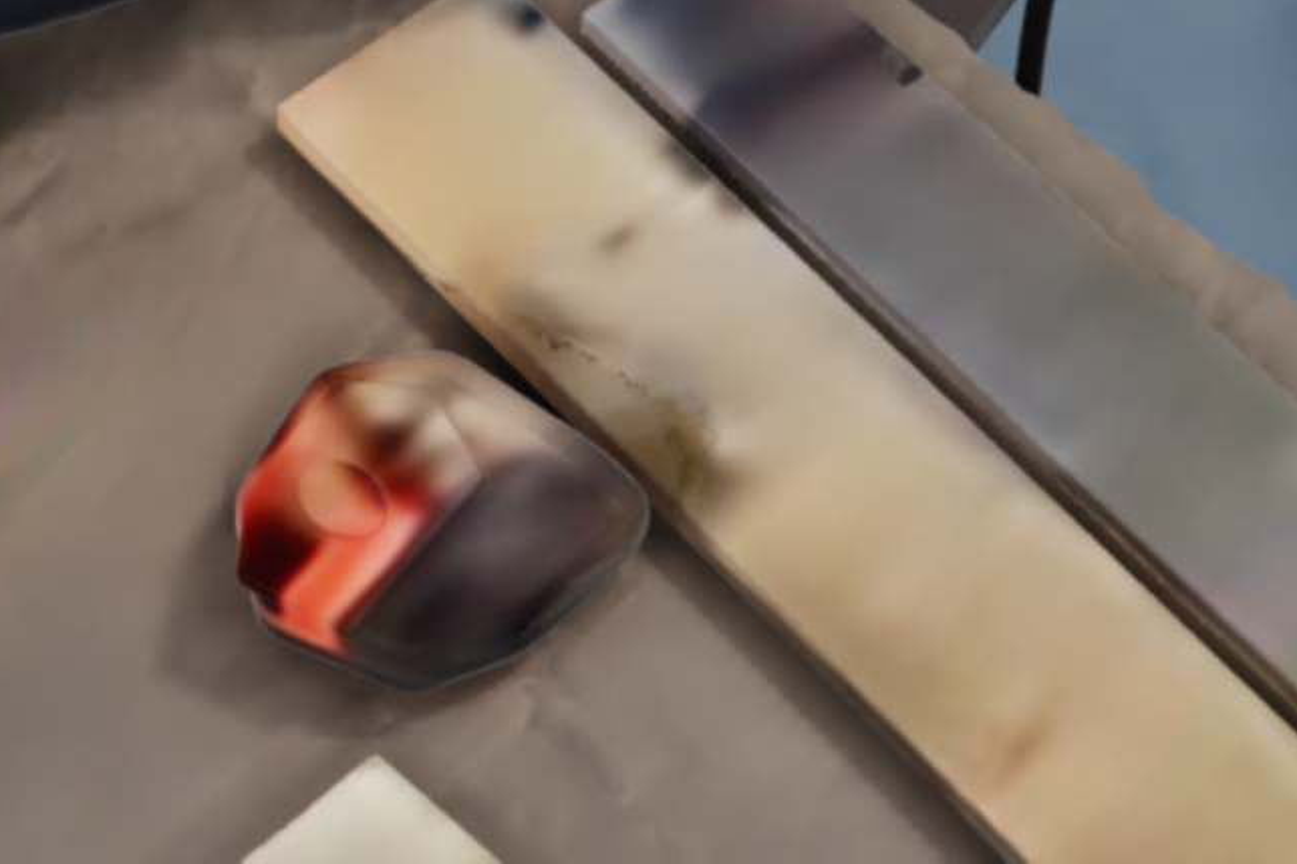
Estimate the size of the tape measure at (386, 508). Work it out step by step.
True size ~ 8.4 cm
Endpoints: (274, 434), (559, 622)
Size in pixels = sqrt((559 - 274)**2 + (622 - 434)**2) = 341 px
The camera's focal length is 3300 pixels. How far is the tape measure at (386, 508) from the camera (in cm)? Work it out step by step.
Depth = focal length * true size / size in pixels = 3300 * 8.4 / 341 = 81.3 cm
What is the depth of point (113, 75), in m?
0.896
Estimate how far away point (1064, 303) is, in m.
0.860
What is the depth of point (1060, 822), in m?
0.784
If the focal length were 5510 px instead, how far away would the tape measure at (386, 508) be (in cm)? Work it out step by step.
Depth = focal length * true size / size in pixels = 5510 * 8.4 / 341 = 135.7 cm
